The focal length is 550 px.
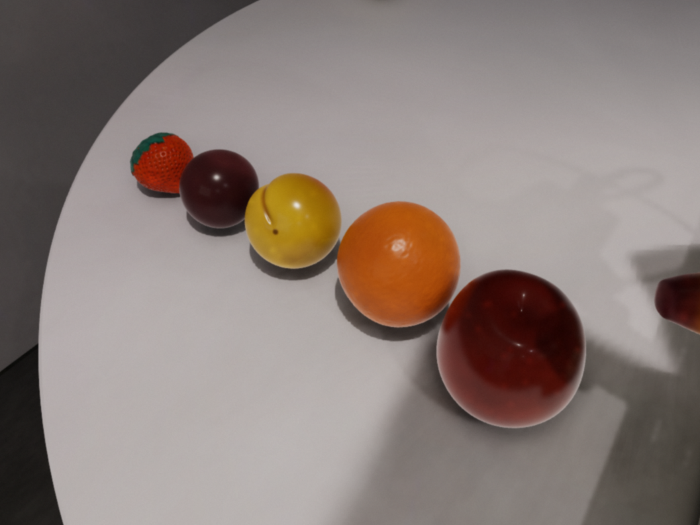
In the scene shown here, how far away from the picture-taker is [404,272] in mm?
284

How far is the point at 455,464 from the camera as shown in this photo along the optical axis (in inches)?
10.92

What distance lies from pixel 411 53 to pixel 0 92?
724mm

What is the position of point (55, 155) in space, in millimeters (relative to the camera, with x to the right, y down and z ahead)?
(-543, -199, 1040)

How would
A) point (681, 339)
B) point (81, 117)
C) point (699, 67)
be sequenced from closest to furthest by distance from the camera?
point (681, 339)
point (699, 67)
point (81, 117)

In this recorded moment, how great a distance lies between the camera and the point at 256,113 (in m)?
0.487

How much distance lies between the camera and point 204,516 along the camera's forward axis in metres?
0.264

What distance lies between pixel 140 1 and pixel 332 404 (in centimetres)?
99.7

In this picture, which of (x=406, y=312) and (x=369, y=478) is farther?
(x=406, y=312)

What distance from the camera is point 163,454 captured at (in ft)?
0.933

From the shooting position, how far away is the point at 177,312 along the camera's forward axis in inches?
13.51

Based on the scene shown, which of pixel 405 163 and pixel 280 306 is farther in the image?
pixel 405 163

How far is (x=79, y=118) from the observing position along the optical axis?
41.04 inches

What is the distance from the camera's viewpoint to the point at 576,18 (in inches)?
24.14

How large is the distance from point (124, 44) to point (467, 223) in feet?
2.991

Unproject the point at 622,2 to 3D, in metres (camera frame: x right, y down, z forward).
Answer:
(0.328, -0.313, 0.642)

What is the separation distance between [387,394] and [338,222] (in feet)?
0.353
